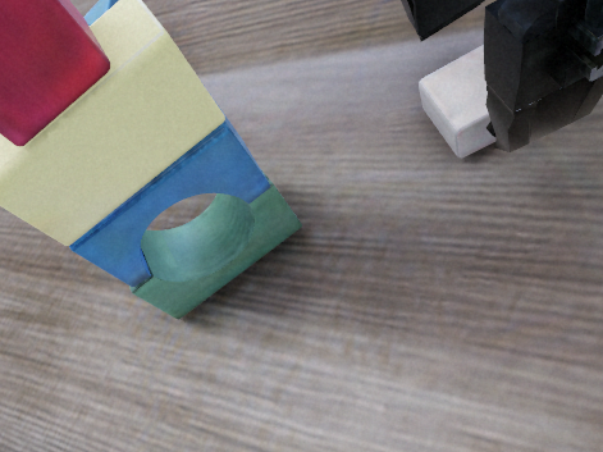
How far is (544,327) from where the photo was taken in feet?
0.428

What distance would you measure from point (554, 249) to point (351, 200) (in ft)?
0.224

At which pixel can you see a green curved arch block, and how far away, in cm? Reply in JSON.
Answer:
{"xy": [219, 247], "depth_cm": 17.3}

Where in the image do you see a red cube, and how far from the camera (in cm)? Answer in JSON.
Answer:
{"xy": [1, 9], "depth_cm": 8.8}

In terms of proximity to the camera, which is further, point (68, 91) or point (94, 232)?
point (94, 232)

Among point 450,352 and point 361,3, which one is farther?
point 361,3

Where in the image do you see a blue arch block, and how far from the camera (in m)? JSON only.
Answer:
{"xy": [113, 247], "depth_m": 0.136}

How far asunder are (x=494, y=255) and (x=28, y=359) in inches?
7.85

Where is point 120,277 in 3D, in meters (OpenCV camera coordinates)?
(-0.061, 0.018, 0.145)

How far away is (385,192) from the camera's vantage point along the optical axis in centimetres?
17.2

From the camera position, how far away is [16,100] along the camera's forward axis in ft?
0.320

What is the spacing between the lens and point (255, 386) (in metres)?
0.150

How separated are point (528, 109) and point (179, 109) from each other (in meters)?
0.085

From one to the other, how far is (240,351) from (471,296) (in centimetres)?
8.0

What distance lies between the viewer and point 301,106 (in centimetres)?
21.2

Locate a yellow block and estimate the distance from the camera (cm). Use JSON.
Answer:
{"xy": [85, 181], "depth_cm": 11.7}

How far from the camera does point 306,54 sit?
22.8 centimetres

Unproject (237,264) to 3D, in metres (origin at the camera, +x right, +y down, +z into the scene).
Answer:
(-0.025, 0.016, 0.170)

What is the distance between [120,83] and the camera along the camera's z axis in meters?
0.107

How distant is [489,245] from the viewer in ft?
0.486

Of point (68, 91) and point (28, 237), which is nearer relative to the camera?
point (68, 91)
